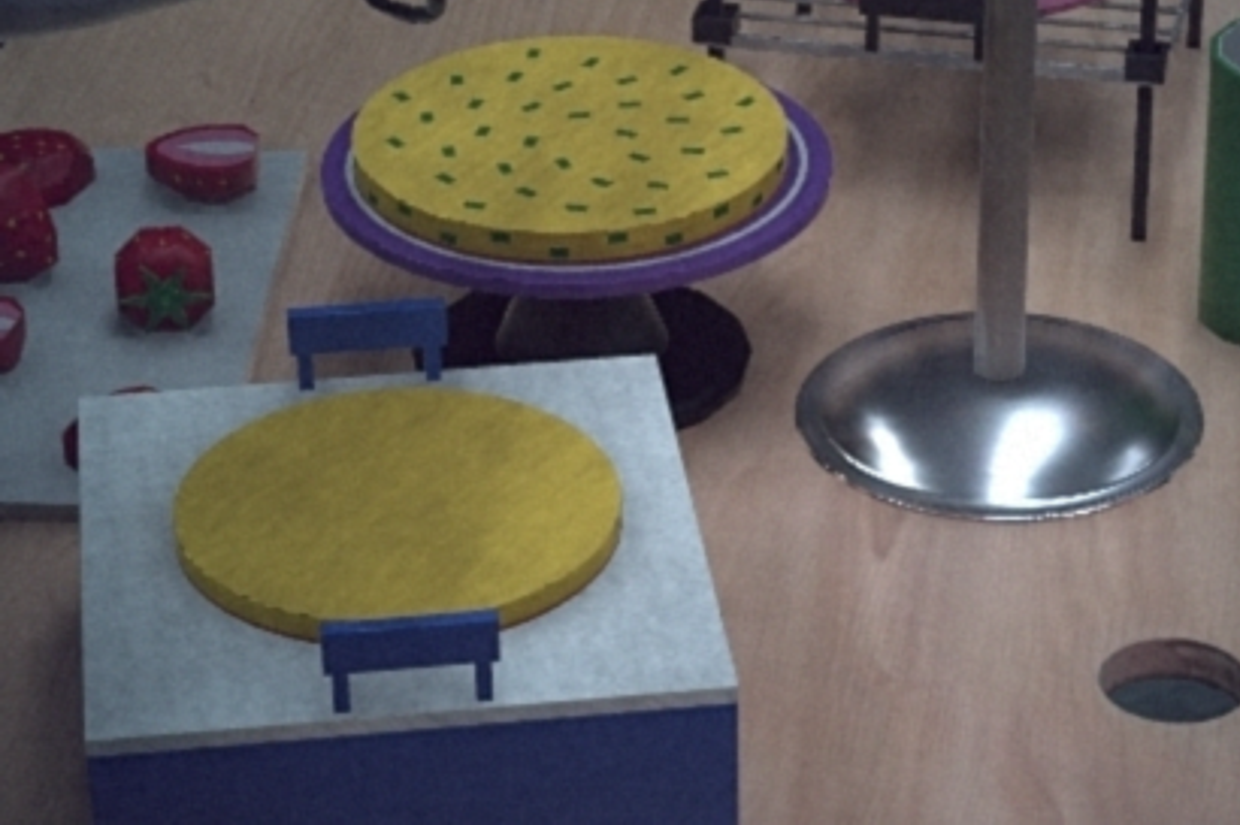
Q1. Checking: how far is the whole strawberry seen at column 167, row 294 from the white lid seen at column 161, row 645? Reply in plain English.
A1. Looks like 1.0 ft.

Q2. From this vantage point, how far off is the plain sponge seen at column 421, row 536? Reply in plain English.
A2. It's roughly 4.4 ft from the lens.

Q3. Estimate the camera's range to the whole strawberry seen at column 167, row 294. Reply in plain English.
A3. I'd say 5.2 ft.

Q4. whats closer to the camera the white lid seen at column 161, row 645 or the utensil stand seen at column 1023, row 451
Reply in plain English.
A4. I'd say the white lid.

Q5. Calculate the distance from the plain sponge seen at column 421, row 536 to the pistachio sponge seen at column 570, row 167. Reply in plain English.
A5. Looks like 0.8 ft.

